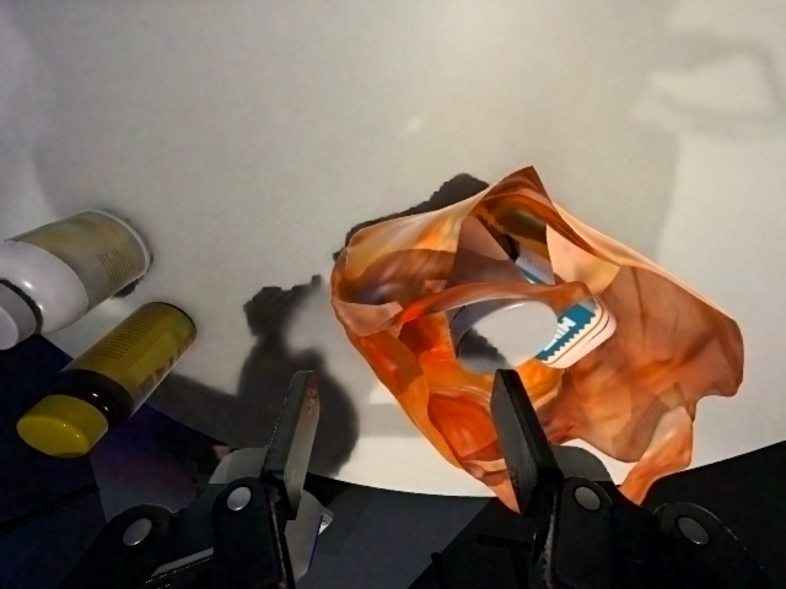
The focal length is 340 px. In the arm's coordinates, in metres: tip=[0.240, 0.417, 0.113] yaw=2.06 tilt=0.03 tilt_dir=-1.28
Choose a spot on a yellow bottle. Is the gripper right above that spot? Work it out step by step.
Yellow bottle: pixel (150, 349)
Spot straight below the gripper: (404, 303)
Offset right in the image ≈ -0.180 m
Offset up in the image ≈ -0.068 m
Image right, in the arm's axes = (cos(yaw), sin(yaw)) = (cos(2.06), sin(2.06)) = (-0.470, 0.883)
Image up, in the arm's axes = (-sin(yaw), cos(yaw)) = (-0.883, -0.470)
Move = offset right × image right + offset up × image up = -0.180 × (-0.470, 0.883) + (-0.068) × (-0.883, -0.470) = (0.145, -0.127) m
Goal = tip + move = (0.240, 0.417) + (0.145, -0.127) = (0.385, 0.290) m
Length of the move = √(0.145² + (-0.127)²) = 0.193 m
Lined up (within 0.02 m)? 0.193 ≥ 0.02, so no
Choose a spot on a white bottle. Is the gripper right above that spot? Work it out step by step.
White bottle: pixel (90, 241)
Spot straight below the gripper: (404, 303)
Offset right in the image ≈ -0.197 m
Offset up in the image ≈ 0.009 m
Image right, in the arm's axes = (cos(yaw), sin(yaw)) = (cos(2.06), sin(2.06)) = (-0.470, 0.883)
Image up, in the arm's axes = (-sin(yaw), cos(yaw)) = (-0.883, -0.470)
Move = offset right × image right + offset up × image up = -0.197 × (-0.470, 0.883) + 0.009 × (-0.883, -0.470) = (0.085, -0.178) m
Goal = tip + move = (0.240, 0.417) + (0.085, -0.178) = (0.325, 0.239) m
Length of the move = √(0.085² + (-0.178)²) = 0.197 m
Lined up (within 0.02 m)? 0.197 ≥ 0.02, so no
